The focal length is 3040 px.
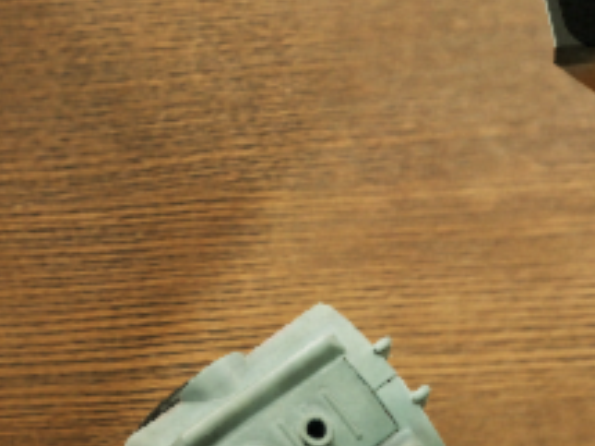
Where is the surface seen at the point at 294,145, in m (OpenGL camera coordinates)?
(-0.001, 0.017, -0.676)

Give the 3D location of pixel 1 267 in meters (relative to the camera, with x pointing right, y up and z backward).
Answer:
(-0.065, -0.010, -0.665)

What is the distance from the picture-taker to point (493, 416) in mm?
658

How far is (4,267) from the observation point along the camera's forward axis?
26.19 inches

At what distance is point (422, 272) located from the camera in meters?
0.668

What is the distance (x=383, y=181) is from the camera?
0.674m

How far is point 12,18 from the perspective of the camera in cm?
68.4

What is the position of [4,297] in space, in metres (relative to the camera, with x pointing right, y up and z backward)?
(-0.064, -0.016, -0.663)

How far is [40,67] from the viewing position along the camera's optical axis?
0.680m

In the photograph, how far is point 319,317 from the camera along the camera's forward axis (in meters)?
0.599

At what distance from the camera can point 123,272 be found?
666mm

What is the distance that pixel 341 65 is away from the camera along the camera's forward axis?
2.238 ft
